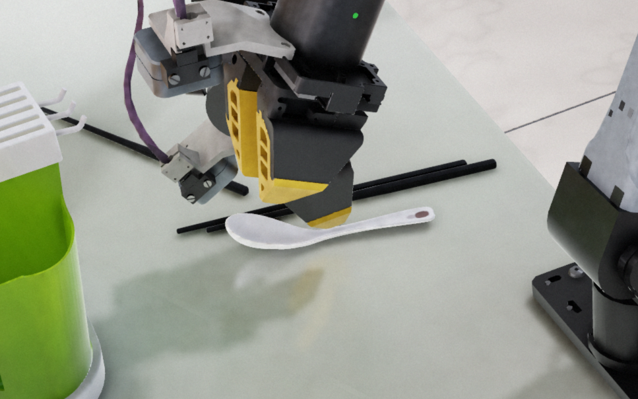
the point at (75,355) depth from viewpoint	1.34 m
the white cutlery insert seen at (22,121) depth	1.33 m
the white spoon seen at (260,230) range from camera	1.49 m
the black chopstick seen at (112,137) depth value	1.63 m
